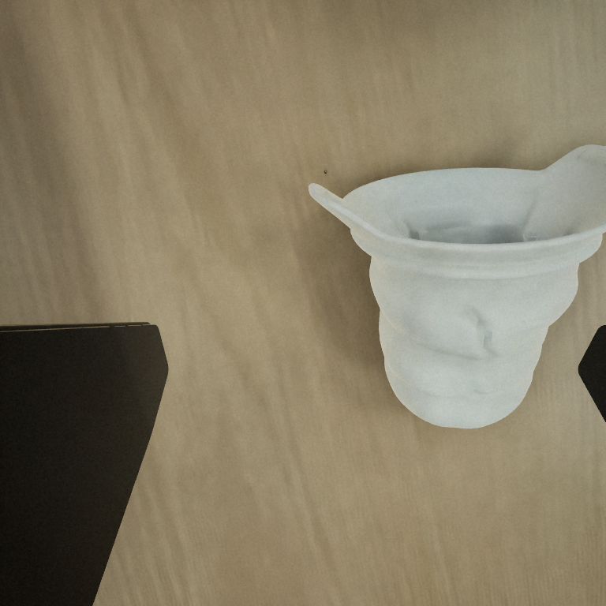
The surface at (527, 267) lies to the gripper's right.
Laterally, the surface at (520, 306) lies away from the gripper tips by 4 cm right.
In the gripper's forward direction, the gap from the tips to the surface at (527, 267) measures 3 cm.
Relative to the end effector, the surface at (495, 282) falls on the right.
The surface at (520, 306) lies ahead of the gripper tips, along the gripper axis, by 4 cm.
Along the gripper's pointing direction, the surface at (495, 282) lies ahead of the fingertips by 3 cm.
